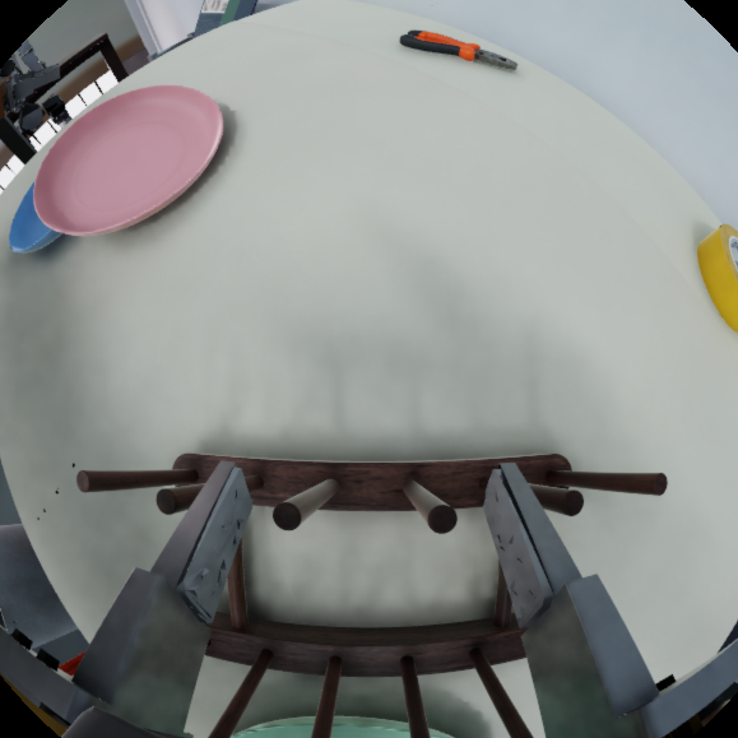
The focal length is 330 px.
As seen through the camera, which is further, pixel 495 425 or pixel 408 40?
pixel 408 40

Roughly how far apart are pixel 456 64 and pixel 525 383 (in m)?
0.396

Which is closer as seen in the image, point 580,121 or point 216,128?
point 216,128

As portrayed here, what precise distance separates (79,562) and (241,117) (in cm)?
41.7

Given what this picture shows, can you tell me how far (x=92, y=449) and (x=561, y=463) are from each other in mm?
298

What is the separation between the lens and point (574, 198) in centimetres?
21.9

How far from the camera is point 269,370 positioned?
18.5cm

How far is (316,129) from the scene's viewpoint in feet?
0.783

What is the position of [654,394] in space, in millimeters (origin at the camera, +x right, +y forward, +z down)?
(205, 177, 18)

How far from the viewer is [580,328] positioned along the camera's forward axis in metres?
0.189

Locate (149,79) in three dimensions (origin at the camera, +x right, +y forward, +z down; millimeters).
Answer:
(-361, 309, -471)

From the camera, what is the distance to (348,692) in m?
0.135

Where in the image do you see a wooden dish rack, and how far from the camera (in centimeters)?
(397, 653), 12.7 centimeters

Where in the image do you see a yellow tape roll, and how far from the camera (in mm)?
(729, 288), 170 mm

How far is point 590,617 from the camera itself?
0.110 ft

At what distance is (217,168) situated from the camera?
0.755ft

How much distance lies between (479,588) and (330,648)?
88 mm

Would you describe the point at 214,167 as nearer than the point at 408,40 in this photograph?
Yes

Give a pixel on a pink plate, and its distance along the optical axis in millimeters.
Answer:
(94, 176), 199 millimeters

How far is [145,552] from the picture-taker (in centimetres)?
15.8
